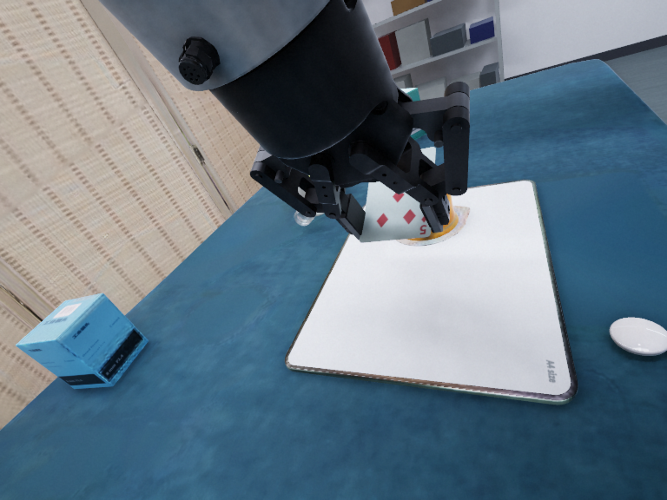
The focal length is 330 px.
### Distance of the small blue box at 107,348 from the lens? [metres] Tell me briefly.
Around 0.367 metres.

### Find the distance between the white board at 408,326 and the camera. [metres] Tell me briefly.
About 0.286 metres.

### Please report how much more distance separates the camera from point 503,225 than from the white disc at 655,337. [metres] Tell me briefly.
Close to 0.147 metres.

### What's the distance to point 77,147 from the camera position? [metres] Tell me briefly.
It's about 0.689 metres away.

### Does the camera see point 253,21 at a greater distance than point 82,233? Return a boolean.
false

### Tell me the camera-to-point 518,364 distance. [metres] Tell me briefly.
The camera is 0.227 metres from point 518,364.

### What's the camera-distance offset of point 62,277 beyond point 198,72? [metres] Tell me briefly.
Point 62,277 is farther by 0.601 metres.

